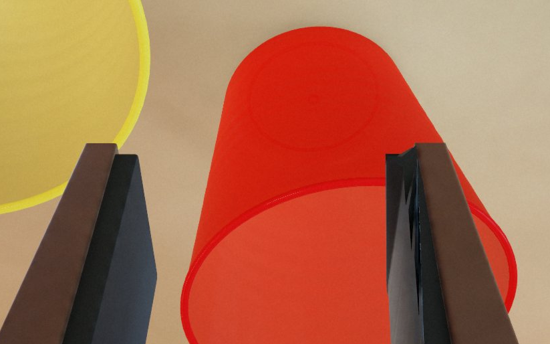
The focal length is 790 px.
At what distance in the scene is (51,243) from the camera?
0.09 metres

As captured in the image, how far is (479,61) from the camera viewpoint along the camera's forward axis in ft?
0.77

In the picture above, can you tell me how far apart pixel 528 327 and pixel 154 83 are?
185mm

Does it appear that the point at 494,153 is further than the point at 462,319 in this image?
Yes

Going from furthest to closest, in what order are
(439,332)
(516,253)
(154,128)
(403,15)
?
(516,253), (154,128), (403,15), (439,332)

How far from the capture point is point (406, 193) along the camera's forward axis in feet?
0.33

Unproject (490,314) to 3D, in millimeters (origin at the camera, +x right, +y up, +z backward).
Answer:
(23, -15, -85)

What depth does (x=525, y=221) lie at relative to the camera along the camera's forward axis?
0.28 m

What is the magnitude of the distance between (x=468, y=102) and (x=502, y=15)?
0.101 feet

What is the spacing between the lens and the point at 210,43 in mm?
224

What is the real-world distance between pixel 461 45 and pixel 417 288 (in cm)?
15.5

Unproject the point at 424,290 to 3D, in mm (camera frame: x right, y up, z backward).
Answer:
(17, -13, -88)

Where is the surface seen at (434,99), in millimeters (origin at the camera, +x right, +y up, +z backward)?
(49, 22, -242)

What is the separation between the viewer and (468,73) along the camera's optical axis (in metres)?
0.24

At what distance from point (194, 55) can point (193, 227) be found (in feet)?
0.23

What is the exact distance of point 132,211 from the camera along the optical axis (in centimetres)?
10.5

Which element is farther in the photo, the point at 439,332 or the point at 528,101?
the point at 528,101

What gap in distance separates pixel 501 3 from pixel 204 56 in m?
0.09

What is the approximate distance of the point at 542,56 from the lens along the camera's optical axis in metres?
0.23

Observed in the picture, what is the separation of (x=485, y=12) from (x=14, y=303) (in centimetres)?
17.3

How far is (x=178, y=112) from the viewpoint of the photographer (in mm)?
239

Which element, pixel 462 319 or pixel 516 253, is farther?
pixel 516 253

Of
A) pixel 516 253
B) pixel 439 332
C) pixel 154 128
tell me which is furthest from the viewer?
pixel 516 253
